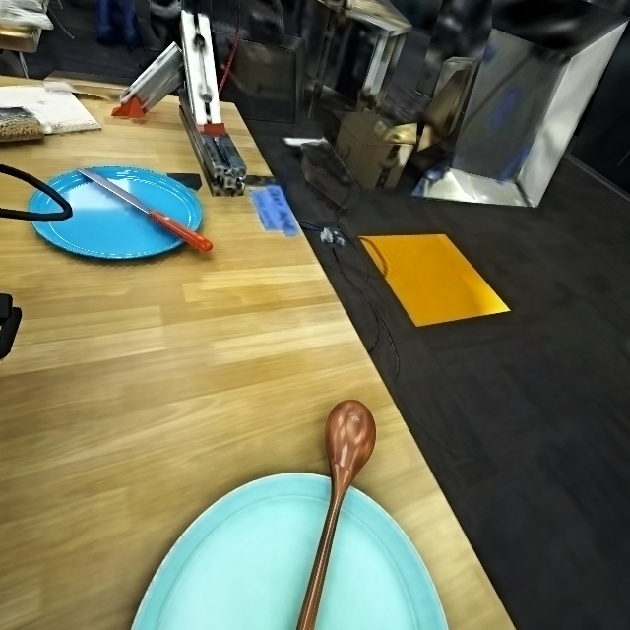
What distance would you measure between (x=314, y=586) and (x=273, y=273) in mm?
297

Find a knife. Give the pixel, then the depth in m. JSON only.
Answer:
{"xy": [199, 244], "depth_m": 0.379}

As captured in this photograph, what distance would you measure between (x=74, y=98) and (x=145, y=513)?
62.3 centimetres

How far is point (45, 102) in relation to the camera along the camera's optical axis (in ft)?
1.69

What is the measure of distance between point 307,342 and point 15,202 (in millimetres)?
358

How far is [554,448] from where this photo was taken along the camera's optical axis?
4.053 feet

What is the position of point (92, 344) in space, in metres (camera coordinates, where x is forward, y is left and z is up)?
(0.298, 0.192, -0.025)

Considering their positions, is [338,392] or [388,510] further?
[338,392]

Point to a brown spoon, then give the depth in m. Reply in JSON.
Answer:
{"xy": [349, 441], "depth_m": 0.262}

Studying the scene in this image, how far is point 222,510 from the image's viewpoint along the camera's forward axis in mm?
234

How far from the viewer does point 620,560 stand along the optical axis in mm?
1033

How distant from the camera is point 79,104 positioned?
0.54 m

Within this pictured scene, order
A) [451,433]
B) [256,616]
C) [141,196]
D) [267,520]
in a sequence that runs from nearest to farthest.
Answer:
[256,616]
[267,520]
[141,196]
[451,433]

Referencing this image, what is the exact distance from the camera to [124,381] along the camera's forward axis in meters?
0.28

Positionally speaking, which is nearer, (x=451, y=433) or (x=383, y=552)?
(x=383, y=552)

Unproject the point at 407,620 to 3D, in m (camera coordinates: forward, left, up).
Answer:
(0.227, -0.060, -0.201)

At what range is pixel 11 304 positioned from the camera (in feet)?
0.50

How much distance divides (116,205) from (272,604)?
42.6 centimetres

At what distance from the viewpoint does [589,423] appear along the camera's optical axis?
135.1 centimetres
